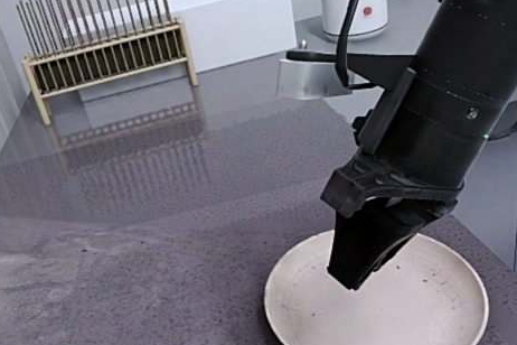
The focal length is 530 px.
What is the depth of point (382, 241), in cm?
30.7
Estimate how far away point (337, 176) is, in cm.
27.3
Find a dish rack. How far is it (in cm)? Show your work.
Location: (44, 75)
Opposite edges: (22, 65), (184, 22)
Span in the image = sqrt((184 - 22)**2 + (65 - 22)**2) = 168 px
Actual span ~ 34.2 cm
Distance from the camera = focal length * actual span / span in the image = 530 * 34.2 / 168 = 107.9 cm
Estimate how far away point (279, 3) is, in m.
1.189
